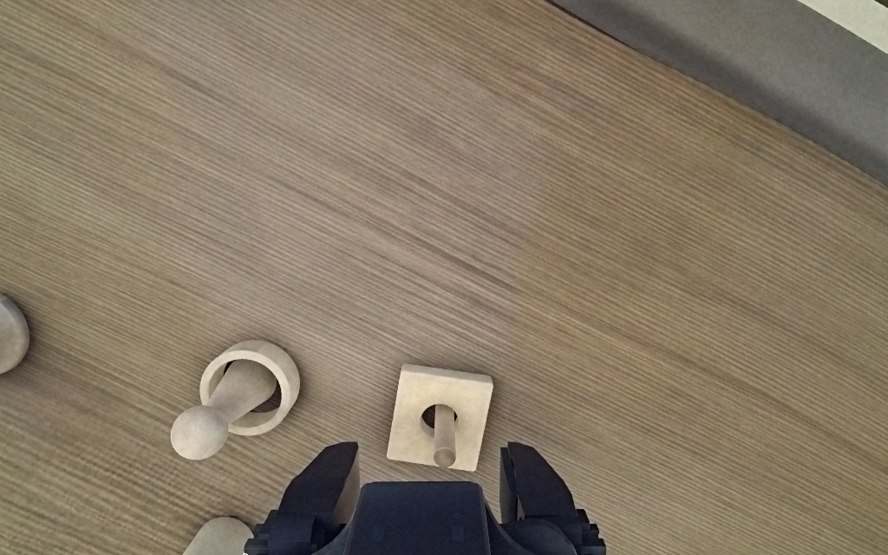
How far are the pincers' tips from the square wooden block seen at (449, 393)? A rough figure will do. 5 cm
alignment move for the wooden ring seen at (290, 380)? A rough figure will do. left: 6 cm and up: 2 cm
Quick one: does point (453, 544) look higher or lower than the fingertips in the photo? lower
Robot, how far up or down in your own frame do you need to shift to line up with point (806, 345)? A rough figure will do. up: 3 cm
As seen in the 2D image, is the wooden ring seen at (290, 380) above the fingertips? yes
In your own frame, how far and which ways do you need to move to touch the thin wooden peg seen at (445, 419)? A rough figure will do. right: 1 cm, up: 0 cm and forward: 4 cm
